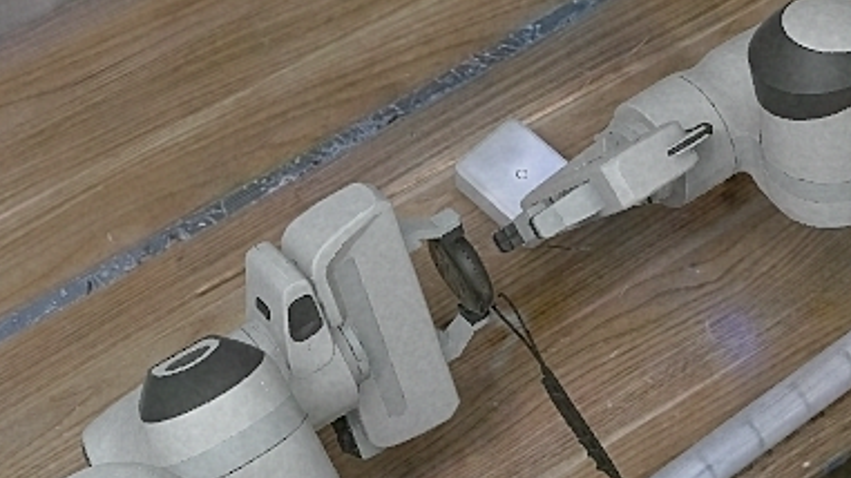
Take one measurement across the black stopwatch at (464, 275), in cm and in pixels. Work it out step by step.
Physical span ≈ 5.7 cm
Endpoints: (448, 243), (484, 314)
Apparent span = √((484 − 448)² + (314 − 243)²) = 80 px
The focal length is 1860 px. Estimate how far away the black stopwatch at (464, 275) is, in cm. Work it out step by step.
Depth = focal length × physical span ÷ apparent span = 1860 × 5.7 ÷ 80 = 132.5 cm
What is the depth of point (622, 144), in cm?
136.5
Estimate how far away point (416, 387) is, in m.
1.315
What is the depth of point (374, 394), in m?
1.298
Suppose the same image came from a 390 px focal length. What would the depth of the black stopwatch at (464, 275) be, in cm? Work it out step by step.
Depth = focal length × physical span ÷ apparent span = 390 × 5.7 ÷ 80 = 27.8 cm
